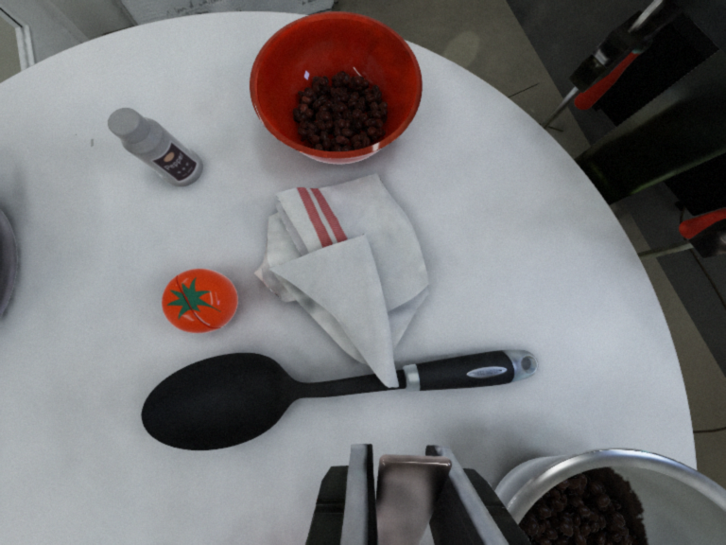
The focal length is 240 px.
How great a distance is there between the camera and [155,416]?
19.3 cm

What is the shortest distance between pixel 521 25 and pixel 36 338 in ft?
6.422

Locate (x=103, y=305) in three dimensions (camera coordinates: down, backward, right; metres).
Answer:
(0.033, -0.247, -0.264)

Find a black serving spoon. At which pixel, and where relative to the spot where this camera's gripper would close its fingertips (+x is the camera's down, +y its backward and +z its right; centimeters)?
[264, 394], offset (5.3, -15.7, -10.5)

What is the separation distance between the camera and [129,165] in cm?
27.4

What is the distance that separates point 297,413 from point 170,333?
0.149 metres

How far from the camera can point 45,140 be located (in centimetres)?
27.9

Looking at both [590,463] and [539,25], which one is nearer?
[590,463]

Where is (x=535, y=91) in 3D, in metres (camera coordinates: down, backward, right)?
(-0.850, -1.141, 0.810)

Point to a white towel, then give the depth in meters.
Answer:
[368,260], 0.188 meters

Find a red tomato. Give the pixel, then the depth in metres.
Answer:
[192,292], 0.208 metres

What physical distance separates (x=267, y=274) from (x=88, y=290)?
19.3cm

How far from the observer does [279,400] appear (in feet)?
0.727

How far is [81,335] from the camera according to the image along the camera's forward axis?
9.53 inches

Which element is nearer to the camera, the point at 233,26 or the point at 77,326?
the point at 77,326

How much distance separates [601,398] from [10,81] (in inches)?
29.28

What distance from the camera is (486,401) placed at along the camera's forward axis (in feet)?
0.762

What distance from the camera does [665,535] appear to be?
0.188m

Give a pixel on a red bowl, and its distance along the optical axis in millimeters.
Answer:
(331,30), 252 millimeters

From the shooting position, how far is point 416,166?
275 millimetres

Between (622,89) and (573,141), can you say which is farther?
(573,141)

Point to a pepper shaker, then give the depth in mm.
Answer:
(129, 123), 203 mm
